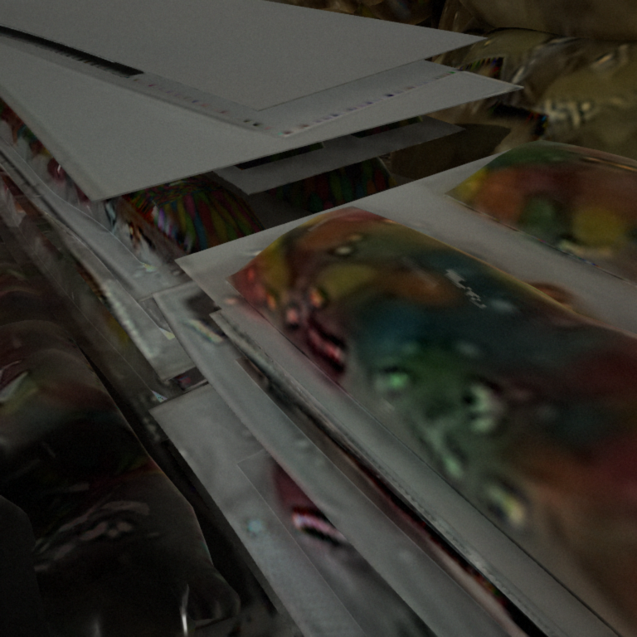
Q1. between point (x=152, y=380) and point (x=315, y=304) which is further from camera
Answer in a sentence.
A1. From the camera's viewpoint, the farther of point (x=152, y=380) and point (x=315, y=304) is point (x=152, y=380).

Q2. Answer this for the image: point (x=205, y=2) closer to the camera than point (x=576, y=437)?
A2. No

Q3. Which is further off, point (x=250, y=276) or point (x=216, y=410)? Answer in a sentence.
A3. Between point (x=250, y=276) and point (x=216, y=410), the greater distance from the camera belongs to point (x=216, y=410).

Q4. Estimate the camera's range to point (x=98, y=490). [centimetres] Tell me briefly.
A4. The scene depth at point (x=98, y=490) is 19 centimeters.

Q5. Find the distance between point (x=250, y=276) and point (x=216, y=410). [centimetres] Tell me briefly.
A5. The distance separating point (x=250, y=276) and point (x=216, y=410) is roughly 7 centimeters.

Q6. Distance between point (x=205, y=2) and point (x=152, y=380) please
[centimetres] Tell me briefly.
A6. The 3D distance between point (x=205, y=2) and point (x=152, y=380) comes to 22 centimeters.

